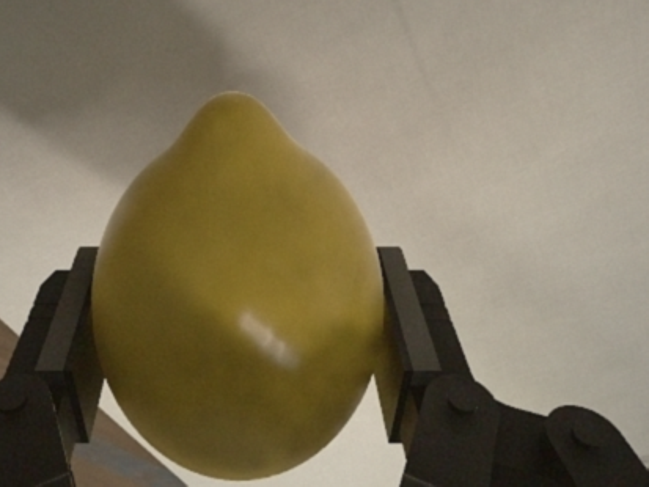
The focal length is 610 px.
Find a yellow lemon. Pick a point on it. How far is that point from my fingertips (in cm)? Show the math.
Where the fingertips would meet: pixel (239, 281), depth: about 14.4 cm
Yellow lemon: pixel (252, 307), depth: about 10.1 cm
Ahead = object depth - fingertip depth = 10.1 - 14.4 = -4.3 cm
Right of the fingertips: about 0.3 cm
Down from the fingertips: about -0.2 cm
Straight-line distance = sqrt(ahead^2 + right^2 + down^2) = sqrt((-4.3)^2 + 0.3^2 + (-0.2)^2) = 4.3 cm
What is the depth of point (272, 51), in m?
0.213
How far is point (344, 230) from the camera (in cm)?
11.1
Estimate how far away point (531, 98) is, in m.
0.222
